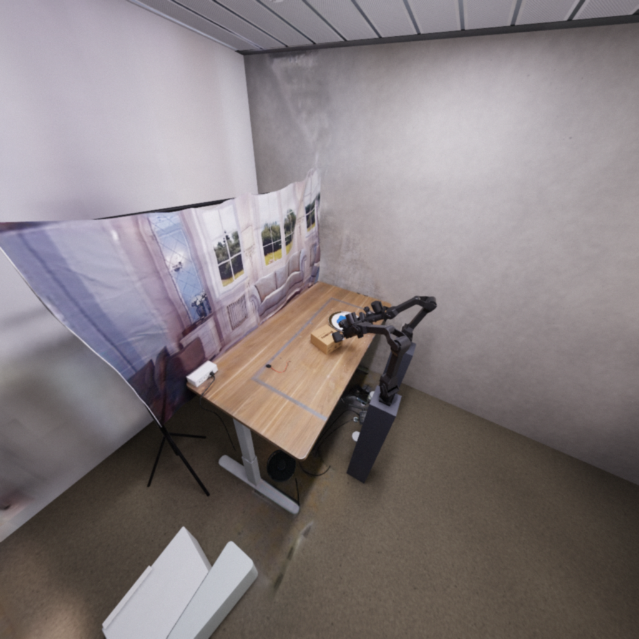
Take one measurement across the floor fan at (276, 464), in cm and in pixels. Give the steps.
Physical size ≈ 20.6 cm
Endpoints: (268, 459), (292, 475)
Size in the image = √((292 - 268)² + (475 - 459)²) = 29 px
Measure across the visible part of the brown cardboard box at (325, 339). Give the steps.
Physical size ≈ 17.4 cm
Endpoints: (318, 328), (332, 351)
Size in the image = √((332 - 318)² + (351 - 328)²) = 27 px
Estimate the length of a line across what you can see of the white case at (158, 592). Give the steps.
Physical size ≈ 25.3 cm
Endpoints: (139, 577), (182, 612)
Size in the image = √((182 - 139)² + (612 - 577)²) = 55 px
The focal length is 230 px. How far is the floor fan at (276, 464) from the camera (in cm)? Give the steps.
Distance from the camera = focal length · physical size / size in the image = 230 · 20.6 / 29 = 163.4 cm
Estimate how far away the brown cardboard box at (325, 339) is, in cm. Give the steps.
Distance from the camera = focal length · physical size / size in the image = 230 · 17.4 / 27 = 148.2 cm
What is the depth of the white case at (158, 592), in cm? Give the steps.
Distance from the camera = focal length · physical size / size in the image = 230 · 25.3 / 55 = 105.8 cm
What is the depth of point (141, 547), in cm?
134.4
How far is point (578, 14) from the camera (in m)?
0.913
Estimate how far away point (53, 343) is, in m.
1.254
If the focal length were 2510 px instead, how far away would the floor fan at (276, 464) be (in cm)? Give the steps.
Distance from the camera = focal length · physical size / size in the image = 2510 · 20.6 / 29 = 1783.0 cm
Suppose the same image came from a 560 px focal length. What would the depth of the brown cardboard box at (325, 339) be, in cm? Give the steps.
Distance from the camera = focal length · physical size / size in the image = 560 · 17.4 / 27 = 360.9 cm
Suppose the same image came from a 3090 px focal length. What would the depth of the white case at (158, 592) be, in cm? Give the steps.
Distance from the camera = focal length · physical size / size in the image = 3090 · 25.3 / 55 = 1421.4 cm
